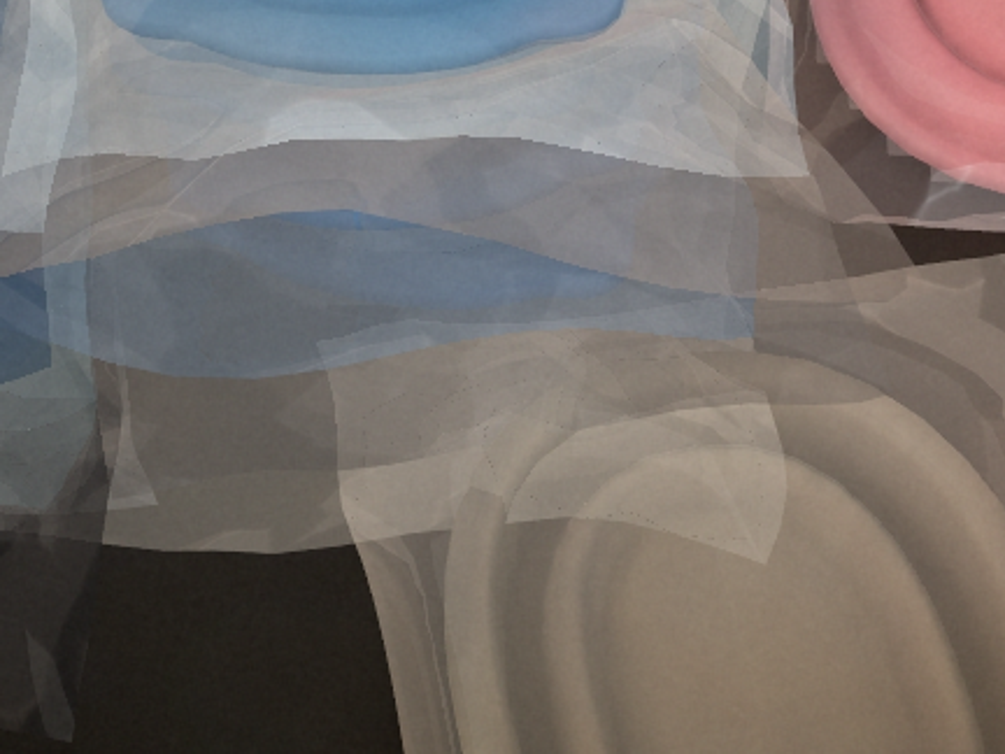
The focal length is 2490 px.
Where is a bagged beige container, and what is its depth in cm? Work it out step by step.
Location: (694, 489)
Edge pixels: (489, 462), (762, 473)
Size in the image = sqrt((762 - 489)^2 + (473 - 462)^2) = 273 px
True size ≈ 4.5 cm
Distance = focal length * true size / size in the image = 2490 * 4.5 / 273 = 41.0 cm
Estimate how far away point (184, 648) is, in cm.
39.7
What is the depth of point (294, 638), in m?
0.399
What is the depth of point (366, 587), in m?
0.407
